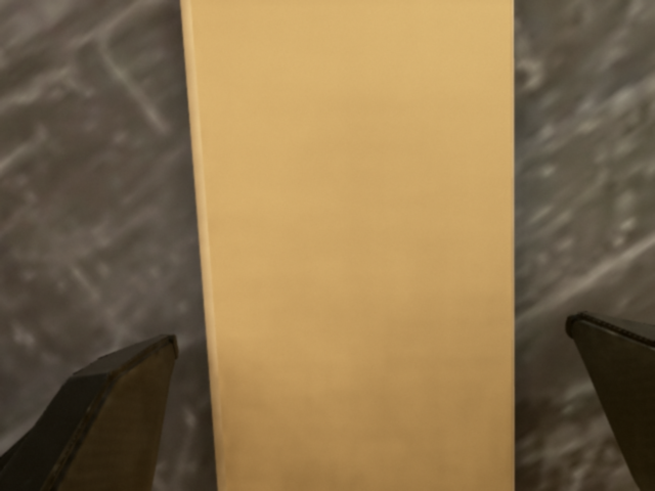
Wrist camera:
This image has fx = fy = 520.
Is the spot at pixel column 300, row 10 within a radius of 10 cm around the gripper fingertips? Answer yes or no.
yes
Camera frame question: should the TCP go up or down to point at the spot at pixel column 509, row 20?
up
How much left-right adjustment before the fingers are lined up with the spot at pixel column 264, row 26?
left: 2.0 cm
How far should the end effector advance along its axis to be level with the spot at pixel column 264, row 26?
1.2 cm
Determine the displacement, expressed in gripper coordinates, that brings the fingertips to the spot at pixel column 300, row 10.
left: 1.4 cm / up: 6.1 cm / forward: 1.3 cm
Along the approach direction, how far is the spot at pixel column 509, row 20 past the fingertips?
1.3 cm
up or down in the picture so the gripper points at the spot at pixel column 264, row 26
up
